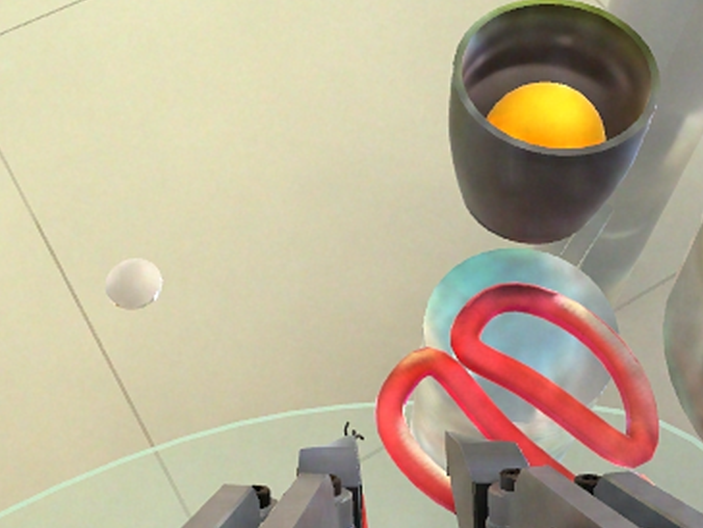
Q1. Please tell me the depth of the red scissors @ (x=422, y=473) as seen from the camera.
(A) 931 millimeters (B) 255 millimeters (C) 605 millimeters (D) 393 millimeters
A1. (B)

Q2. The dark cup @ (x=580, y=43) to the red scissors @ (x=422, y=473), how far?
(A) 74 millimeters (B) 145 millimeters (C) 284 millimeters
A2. (B)

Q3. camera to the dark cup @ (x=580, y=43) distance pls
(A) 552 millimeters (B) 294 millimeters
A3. (B)

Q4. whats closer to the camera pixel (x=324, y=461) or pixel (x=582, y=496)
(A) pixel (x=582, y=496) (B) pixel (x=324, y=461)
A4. (A)

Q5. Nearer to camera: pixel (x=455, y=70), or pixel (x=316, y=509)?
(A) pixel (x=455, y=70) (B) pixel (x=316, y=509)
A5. (B)

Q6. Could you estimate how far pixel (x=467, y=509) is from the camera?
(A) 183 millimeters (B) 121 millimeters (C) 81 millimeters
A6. (A)

